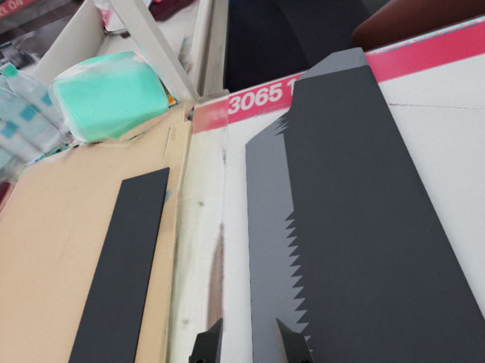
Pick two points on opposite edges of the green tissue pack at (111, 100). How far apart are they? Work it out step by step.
Physical size: about 15.1 cm
Edge pixels: (87, 59), (133, 136)
Apparent size = sqrt((133 - 87)^2 + (136 - 59)^2) = 90 px
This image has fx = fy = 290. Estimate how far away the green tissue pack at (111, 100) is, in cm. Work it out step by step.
Depth = focal length * physical size / apparent size = 290 * 15.1 / 90 = 48.7 cm
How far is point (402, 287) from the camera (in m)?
0.223
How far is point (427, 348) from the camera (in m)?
0.198
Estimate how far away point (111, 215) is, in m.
0.401
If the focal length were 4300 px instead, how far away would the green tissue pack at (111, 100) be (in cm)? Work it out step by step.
Depth = focal length * physical size / apparent size = 4300 * 15.1 / 90 = 721.4 cm
